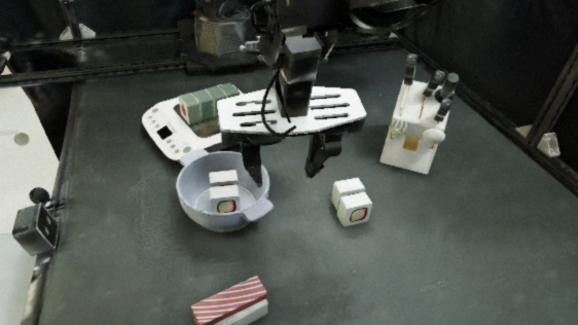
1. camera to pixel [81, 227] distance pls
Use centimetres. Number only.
51.0
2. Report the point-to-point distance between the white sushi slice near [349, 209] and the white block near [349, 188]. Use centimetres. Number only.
3.5
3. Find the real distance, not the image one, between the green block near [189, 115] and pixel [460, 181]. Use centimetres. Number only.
43.1
